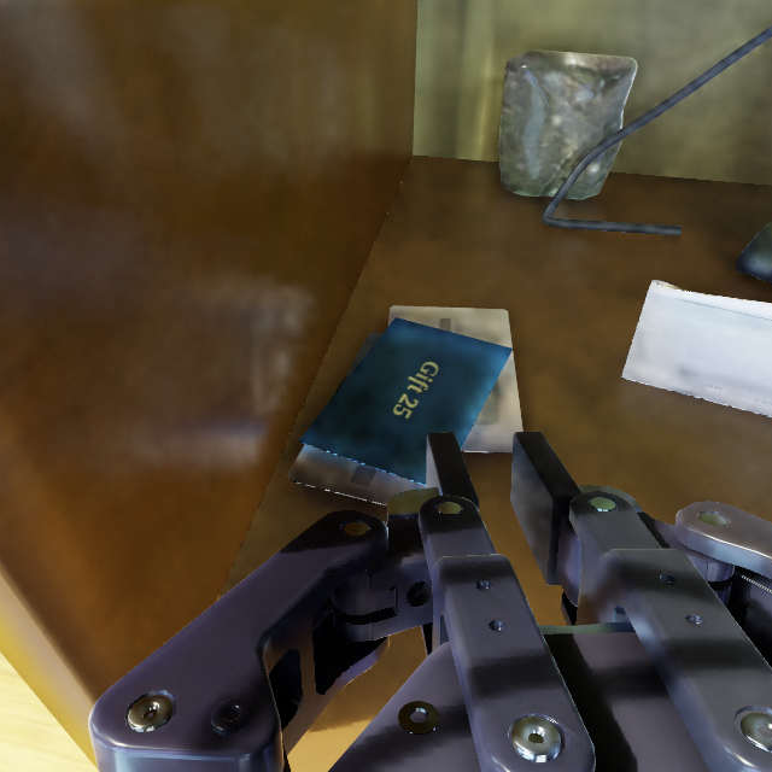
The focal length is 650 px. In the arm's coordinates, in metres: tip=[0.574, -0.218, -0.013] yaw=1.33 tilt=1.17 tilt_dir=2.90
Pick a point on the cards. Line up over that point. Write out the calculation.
Cards: pixel (381, 403)
Spot straight below the gripper: (469, 562)
Gap right in the picture ≈ -0.025 m
Gap up in the picture ≈ 0.064 m
Picture right, in the arm's axes = (cos(yaw), sin(yaw)) = (cos(1.33), sin(1.33)) = (0.238, 0.971)
Picture up, in the arm's axes = (-sin(yaw), cos(yaw)) = (-0.971, 0.238)
Move = gap right × picture right + gap up × picture up = -0.025 × (0.238, 0.971) + 0.064 × (-0.971, 0.238) = (-0.068, -0.009) m
New position = tip + move = (0.574, -0.218) + (-0.068, -0.009) = (0.506, -0.227) m
Length of the move = √((-0.068)² + (-0.009)²) = 0.069 m
Lined up to begin with (within 0.02 m)? 0.069 ≥ 0.02, so no
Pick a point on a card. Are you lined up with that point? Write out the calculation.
Card: pixel (338, 479)
Spot straight below the gripper: (469, 562)
Gap right in the picture ≈ -0.041 m
Gap up in the picture ≈ 0.030 m
Picture right, in the arm's axes = (cos(yaw), sin(yaw)) = (cos(1.33), sin(1.33)) = (0.238, 0.971)
Picture up, in the arm's axes = (-sin(yaw), cos(yaw)) = (-0.971, 0.238)
Move = gap right × picture right + gap up × picture up = -0.041 × (0.238, 0.971) + 0.030 × (-0.971, 0.238) = (-0.039, -0.033) m
New position = tip + move = (0.574, -0.218) + (-0.039, -0.033) = (0.535, -0.251) m
Length of the move = √((-0.039)² + (-0.033)²) = 0.051 m
Lined up (within 0.02 m)? 0.051 ≥ 0.02, so no
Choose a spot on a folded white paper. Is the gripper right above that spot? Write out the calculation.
Folded white paper: pixel (706, 333)
Spot straight below the gripper: (469, 562)
Gap right in the picture ≈ 0.119 m
Gap up in the picture ≈ 0.111 m
Picture right, in the arm's axes = (cos(yaw), sin(yaw)) = (cos(1.33), sin(1.33)) = (0.238, 0.971)
Picture up, in the arm's axes = (-sin(yaw), cos(yaw)) = (-0.971, 0.238)
Move = gap right × picture right + gap up × picture up = 0.119 × (0.238, 0.971) + 0.111 × (-0.971, 0.238) = (-0.079, 0.142) m
New position = tip + move = (0.574, -0.218) + (-0.079, 0.142) = (0.495, -0.076) m
Length of the move = √((-0.079)² + 0.142²) = 0.162 m
Lined up (within 0.02 m)? 0.162 ≥ 0.02, so no
